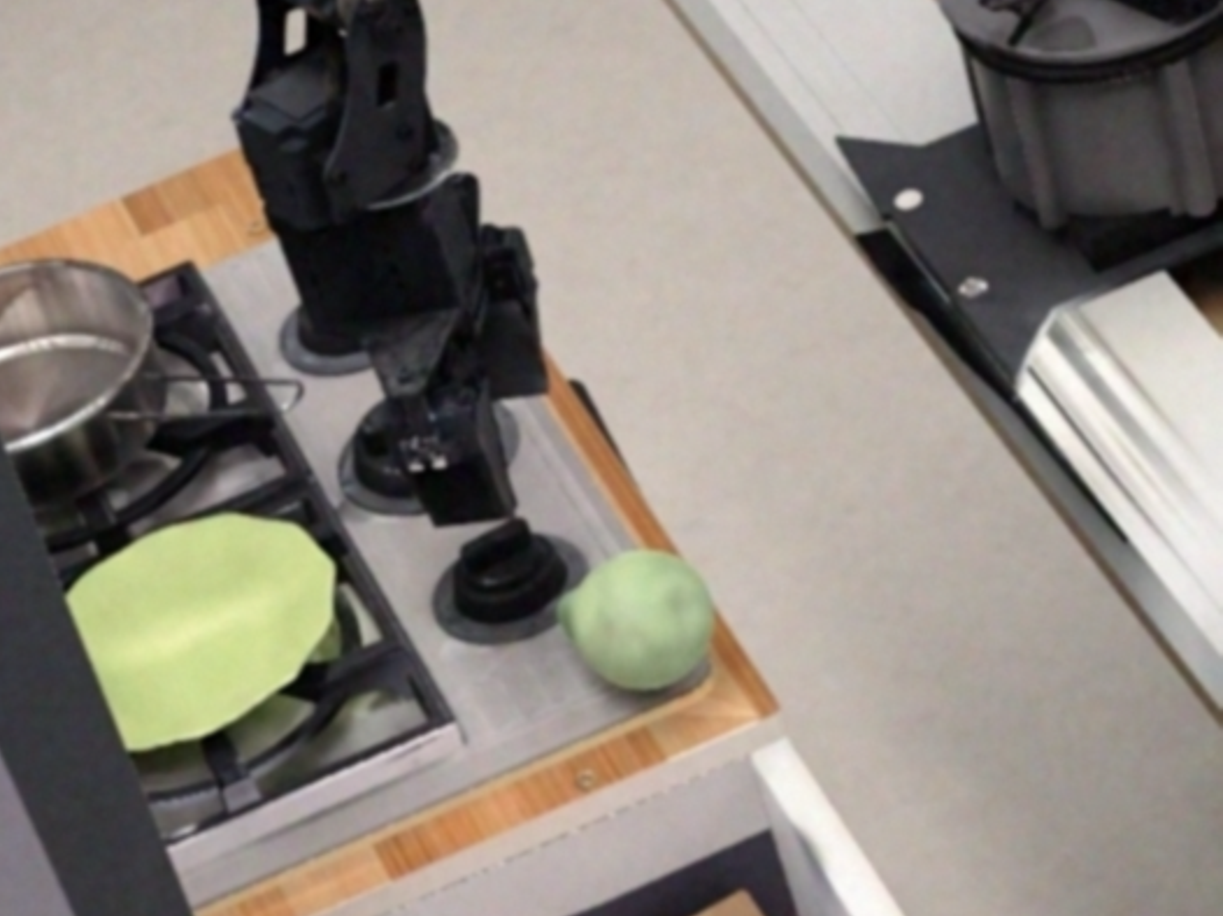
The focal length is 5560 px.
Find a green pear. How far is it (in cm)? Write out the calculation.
Position in the image: (619, 607)
Endpoints: (590, 664), (697, 572)
Size in the image = sqrt((697 - 590)^2 + (664 - 572)^2) = 141 px
True size: about 4.1 cm
Depth = focal length * true size / size in the image = 5560 * 4.1 / 141 = 161.7 cm
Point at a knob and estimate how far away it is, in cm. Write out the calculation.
Position in the image: (491, 575)
Endpoints: (453, 603), (555, 548)
Size in the image = sqrt((555 - 453)^2 + (603 - 548)^2) = 116 px
True size: about 3.5 cm
Depth = focal length * true size / size in the image = 5560 * 3.5 / 116 = 167.8 cm
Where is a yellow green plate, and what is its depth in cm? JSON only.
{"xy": [203, 617], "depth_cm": 167.7}
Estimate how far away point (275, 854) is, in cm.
162.5
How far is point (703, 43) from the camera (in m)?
1.947
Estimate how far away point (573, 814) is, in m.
1.626
